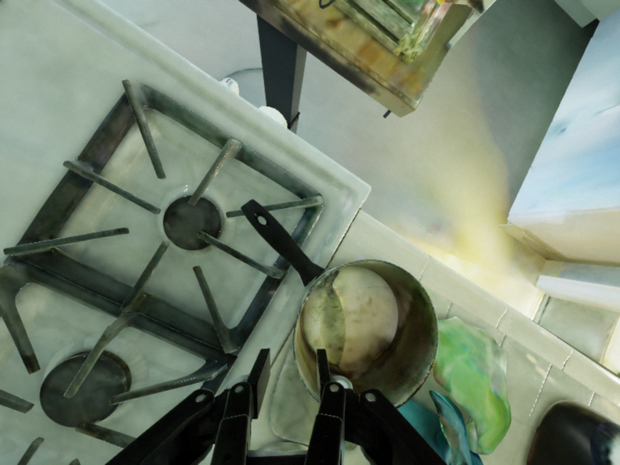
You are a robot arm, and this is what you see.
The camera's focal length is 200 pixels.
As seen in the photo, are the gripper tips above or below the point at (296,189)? below
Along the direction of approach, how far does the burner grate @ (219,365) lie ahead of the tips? 8 centimeters
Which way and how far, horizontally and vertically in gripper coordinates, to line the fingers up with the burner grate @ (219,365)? left: 9 centimeters and down: 5 centimeters
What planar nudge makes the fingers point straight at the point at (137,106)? left: 16 centimeters and up: 23 centimeters
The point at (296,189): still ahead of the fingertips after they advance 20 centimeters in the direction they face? nope
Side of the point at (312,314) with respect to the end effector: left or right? right
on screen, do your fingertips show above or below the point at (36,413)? above
